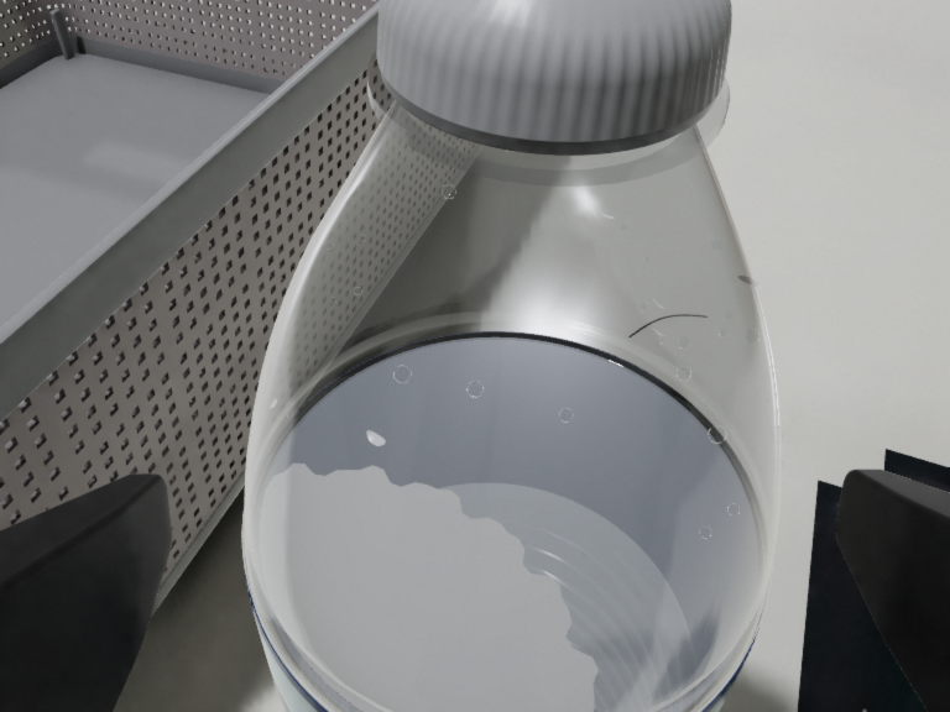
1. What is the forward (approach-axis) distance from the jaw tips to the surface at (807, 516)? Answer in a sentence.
To be level with the surface at (807, 516), the gripper must still advance 14.0 centimetres.
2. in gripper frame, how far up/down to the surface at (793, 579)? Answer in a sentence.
For the arm to point straight at the surface at (793, 579), its up/down shift in the tool frame is 9.3 centimetres down.
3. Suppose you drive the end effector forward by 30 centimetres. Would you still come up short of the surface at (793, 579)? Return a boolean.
False
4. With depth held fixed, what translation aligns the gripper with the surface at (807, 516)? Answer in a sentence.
The alignment correction needed for the surface at (807, 516) in the gripper frame is 11.0 centimetres to the right and 8.3 centimetres down.
